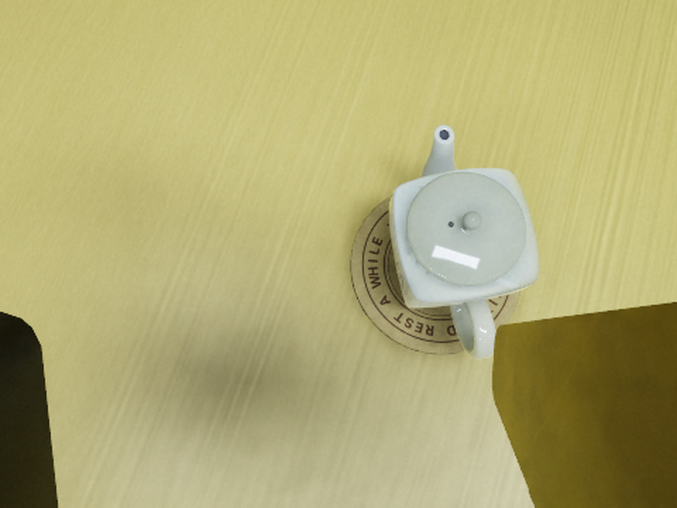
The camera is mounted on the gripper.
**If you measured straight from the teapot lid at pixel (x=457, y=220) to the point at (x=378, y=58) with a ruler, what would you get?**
157 millimeters

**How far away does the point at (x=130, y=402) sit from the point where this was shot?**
304 millimeters

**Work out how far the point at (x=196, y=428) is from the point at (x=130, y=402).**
38 millimeters

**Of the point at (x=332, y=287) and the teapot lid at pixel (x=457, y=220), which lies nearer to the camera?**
the teapot lid at pixel (x=457, y=220)

